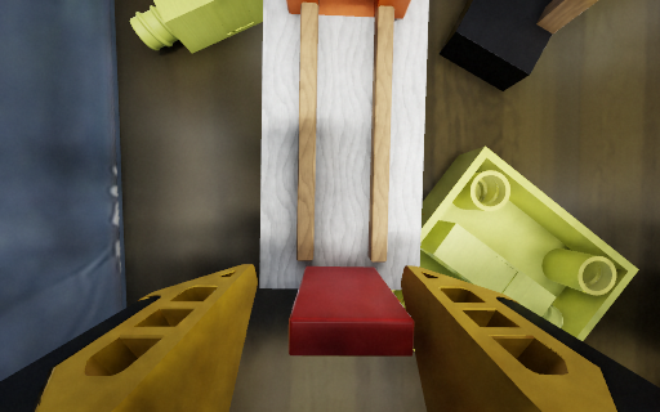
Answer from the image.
closer object to fingertips the spot at x=22, y=193 vs the spot at x=334, y=43 = the spot at x=334, y=43
the spot at x=561, y=1 left/right from fingers = 167 mm to the right
estimated depth of the spot at x=561, y=1 = 138 mm
